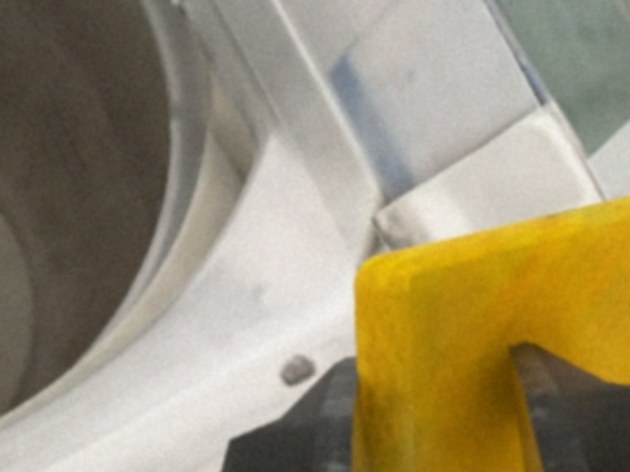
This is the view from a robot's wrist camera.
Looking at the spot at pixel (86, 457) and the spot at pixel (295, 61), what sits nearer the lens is the spot at pixel (86, 457).
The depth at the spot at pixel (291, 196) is 14.0 in.
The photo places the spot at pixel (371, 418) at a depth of 4.9 in.
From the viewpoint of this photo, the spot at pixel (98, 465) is 10.5 in away.
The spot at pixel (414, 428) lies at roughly 4.7 in from the camera.
